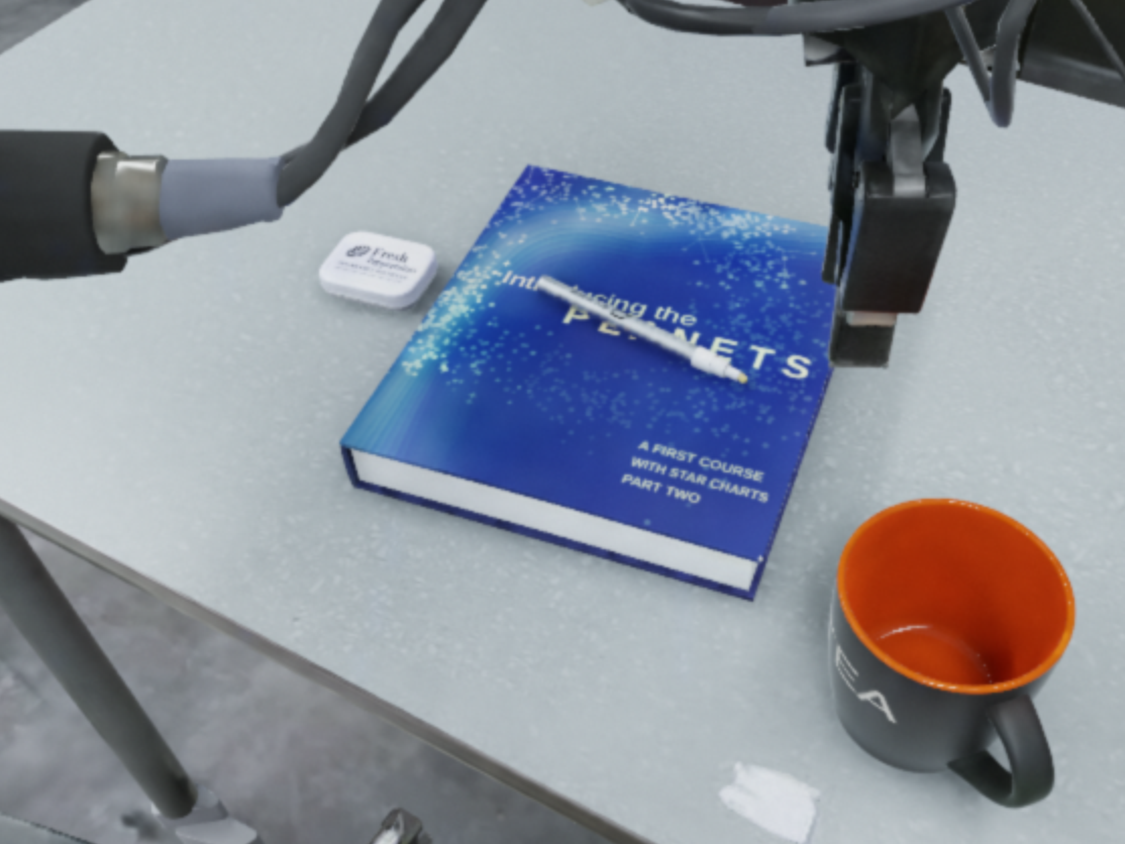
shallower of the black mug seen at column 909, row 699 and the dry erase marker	The black mug.
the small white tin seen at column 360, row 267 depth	664 millimeters.
